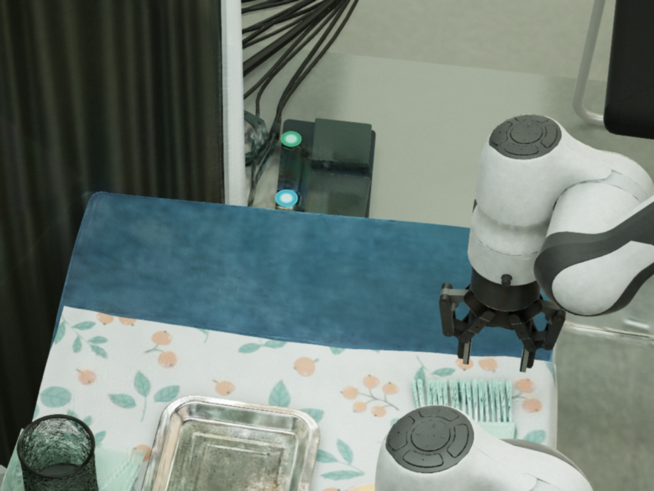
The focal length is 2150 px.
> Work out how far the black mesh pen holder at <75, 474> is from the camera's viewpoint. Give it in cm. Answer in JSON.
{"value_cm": 235}
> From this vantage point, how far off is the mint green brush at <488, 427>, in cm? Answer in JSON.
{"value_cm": 251}
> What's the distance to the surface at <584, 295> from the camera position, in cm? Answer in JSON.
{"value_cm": 208}
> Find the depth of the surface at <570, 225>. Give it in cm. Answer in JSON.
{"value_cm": 209}
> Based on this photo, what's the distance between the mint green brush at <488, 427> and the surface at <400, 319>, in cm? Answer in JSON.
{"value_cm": 19}
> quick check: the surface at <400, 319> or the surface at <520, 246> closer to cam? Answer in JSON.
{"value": "surface at <520, 246>"}
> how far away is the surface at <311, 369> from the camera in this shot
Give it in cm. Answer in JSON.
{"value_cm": 256}
